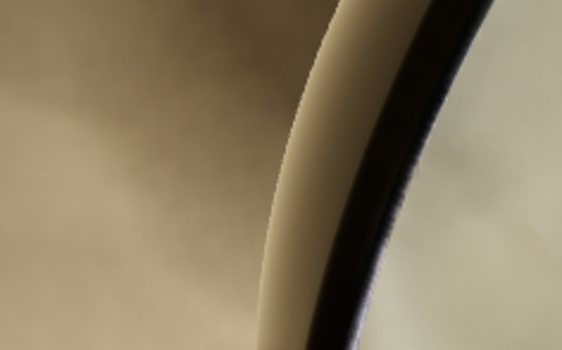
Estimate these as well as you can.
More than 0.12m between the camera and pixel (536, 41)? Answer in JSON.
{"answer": true}
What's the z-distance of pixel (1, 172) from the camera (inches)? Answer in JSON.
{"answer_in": 7.3}
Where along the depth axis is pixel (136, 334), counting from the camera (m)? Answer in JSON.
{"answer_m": 0.221}
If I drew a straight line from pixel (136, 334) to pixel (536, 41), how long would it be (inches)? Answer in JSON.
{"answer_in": 4.2}
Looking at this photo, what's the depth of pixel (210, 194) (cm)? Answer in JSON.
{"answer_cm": 21.5}
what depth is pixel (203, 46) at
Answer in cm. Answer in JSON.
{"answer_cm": 19.9}
